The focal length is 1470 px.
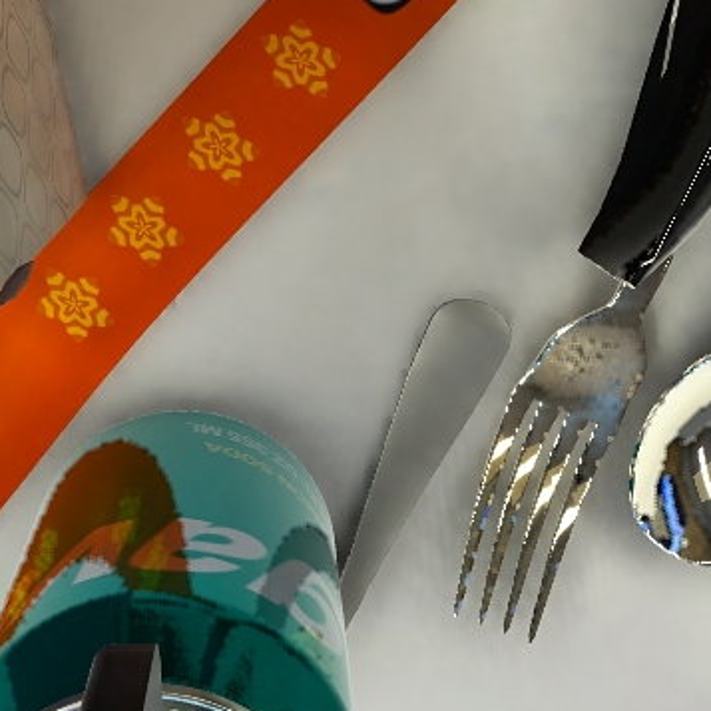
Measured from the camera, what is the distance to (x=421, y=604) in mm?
335

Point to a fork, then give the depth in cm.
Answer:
[568,379], 31.9 cm

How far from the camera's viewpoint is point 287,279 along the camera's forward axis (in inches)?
12.34

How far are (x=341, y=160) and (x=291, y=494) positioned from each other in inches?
2.82

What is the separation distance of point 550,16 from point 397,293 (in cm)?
6.5

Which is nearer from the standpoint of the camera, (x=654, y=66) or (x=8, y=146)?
(x=8, y=146)

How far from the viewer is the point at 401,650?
13.28 inches

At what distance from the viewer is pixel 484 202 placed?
0.312m

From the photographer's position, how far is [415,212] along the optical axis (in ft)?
1.021

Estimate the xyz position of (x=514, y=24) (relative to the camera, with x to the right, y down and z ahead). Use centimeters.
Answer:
(3.2, -6.7, 30.3)

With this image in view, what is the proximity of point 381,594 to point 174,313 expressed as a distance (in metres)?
0.080

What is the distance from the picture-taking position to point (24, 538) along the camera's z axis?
0.325m

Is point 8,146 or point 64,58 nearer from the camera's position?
point 8,146

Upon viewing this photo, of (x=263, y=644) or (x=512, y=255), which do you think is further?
(x=512, y=255)

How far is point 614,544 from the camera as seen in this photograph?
1.094 ft

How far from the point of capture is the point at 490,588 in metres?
0.315

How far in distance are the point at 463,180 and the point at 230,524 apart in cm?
9.8

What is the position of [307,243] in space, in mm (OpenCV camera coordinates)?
(-10, -24, 312)
